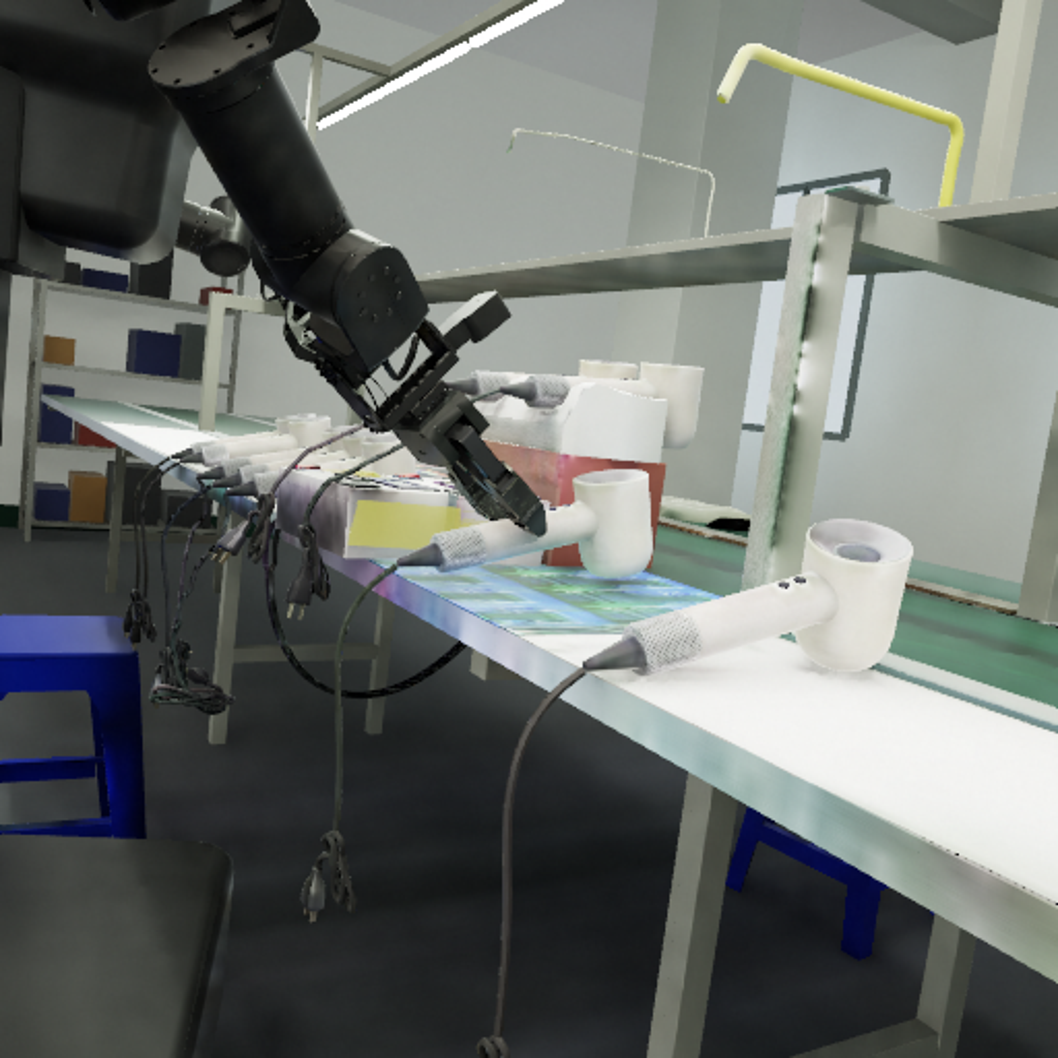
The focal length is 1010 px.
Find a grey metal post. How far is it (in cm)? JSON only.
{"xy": [769, 565], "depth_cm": 98.4}
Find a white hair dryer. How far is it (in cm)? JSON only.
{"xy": [862, 573], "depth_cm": 74.8}
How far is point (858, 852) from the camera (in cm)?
50.3
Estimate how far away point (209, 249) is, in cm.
155.2
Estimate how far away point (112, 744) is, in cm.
183.6
